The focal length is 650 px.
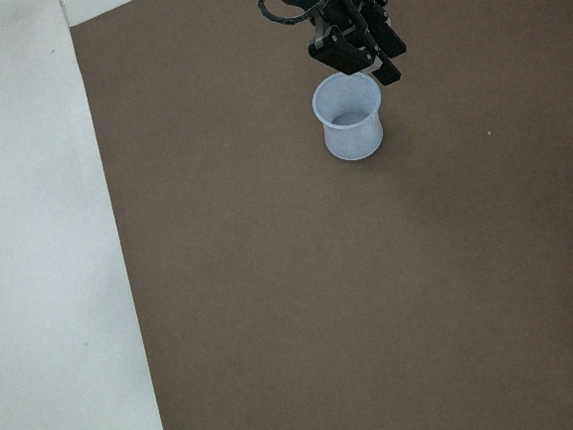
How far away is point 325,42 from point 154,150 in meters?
0.51

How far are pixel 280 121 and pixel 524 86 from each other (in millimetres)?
357

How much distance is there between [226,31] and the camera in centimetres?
107.8

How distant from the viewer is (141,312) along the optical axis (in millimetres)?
901

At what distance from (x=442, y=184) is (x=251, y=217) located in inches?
10.63

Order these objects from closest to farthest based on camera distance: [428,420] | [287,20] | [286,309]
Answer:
[287,20] → [428,420] → [286,309]

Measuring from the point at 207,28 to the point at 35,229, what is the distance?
429mm

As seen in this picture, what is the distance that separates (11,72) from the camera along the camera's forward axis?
1.15m

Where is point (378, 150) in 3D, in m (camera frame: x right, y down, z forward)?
(0.132, -0.092, 0.926)

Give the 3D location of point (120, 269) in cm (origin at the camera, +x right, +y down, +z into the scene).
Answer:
(-23.8, 7.8, 93.6)

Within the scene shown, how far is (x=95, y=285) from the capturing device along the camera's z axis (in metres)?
0.93

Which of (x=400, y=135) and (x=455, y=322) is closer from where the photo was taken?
(x=455, y=322)

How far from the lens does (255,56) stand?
104.4 centimetres

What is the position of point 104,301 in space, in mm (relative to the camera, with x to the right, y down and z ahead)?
(-256, 122, 921)

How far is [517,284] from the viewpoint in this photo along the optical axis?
0.81 m

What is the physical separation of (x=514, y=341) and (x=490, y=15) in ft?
1.64

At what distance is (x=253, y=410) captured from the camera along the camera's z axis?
0.81m

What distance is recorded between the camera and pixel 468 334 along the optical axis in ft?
2.61

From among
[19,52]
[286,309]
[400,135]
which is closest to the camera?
[286,309]

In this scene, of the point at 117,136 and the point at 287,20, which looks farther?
the point at 117,136

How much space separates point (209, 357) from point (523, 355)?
39.4 cm

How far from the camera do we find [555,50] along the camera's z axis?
0.93 m

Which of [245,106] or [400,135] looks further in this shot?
[245,106]
